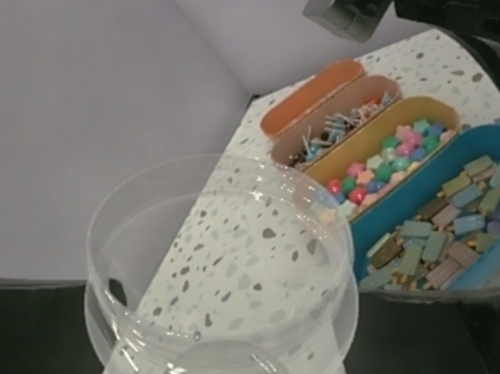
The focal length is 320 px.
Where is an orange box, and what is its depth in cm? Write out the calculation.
Location: (271, 125)
Edge pixels: (263, 132), (359, 62)
Span in the image = sqrt((359 - 263)^2 + (132 - 62)^2) = 119 px
Actual span: about 19.4 cm
Depth = focal length * actual span / span in the image = 320 * 19.4 / 119 = 52.2 cm
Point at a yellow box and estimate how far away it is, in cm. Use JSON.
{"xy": [333, 165], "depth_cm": 34.2}
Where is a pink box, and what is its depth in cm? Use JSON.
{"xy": [281, 147], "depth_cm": 43.7}
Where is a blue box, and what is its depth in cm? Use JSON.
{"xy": [398, 210], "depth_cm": 24.8}
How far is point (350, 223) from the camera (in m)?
0.25
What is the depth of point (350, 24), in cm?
12.1
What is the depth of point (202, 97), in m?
0.68
